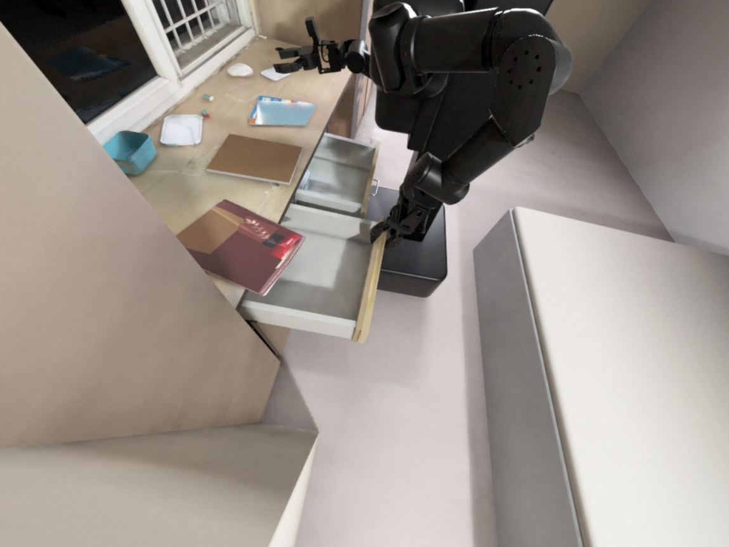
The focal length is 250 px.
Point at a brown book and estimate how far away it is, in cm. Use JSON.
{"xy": [246, 161], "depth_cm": 90.3}
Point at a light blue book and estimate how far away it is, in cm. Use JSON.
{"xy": [280, 108], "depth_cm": 111.8}
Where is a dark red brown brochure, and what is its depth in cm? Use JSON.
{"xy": [258, 239], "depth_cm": 74.9}
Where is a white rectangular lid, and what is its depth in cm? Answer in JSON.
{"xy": [172, 132], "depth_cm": 93.2}
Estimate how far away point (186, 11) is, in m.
1.293
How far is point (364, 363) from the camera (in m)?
1.282
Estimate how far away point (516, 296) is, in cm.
121.0
